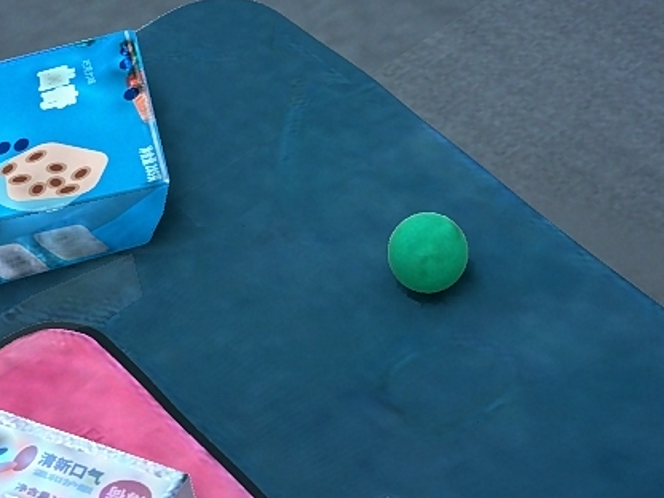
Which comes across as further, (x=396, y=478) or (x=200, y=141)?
(x=200, y=141)

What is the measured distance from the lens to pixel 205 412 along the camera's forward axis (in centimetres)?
131.7

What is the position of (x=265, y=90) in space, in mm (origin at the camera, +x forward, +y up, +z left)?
(1515, 112, 47)

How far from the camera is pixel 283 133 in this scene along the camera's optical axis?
1.482 metres

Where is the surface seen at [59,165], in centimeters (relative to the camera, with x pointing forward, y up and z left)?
(141.0, 5.5, 17.9)

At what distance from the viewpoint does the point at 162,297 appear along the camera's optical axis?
1388 mm

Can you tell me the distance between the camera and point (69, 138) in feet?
4.682

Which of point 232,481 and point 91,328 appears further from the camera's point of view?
point 91,328

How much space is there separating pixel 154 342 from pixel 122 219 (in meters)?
0.090

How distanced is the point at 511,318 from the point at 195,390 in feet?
0.662

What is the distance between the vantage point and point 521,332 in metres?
1.330

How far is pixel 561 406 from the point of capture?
1287mm

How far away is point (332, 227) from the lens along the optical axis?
4.637 feet

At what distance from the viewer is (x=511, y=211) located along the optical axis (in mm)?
1404

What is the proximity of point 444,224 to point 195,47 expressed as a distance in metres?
0.305

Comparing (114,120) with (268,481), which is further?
(114,120)

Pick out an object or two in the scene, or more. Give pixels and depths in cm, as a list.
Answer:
- blue cloth (112, 296): 139.2 cm
- green ball (434, 240): 133.0 cm
- blue snack box (61, 114): 144.5 cm

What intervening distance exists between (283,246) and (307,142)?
0.098 m
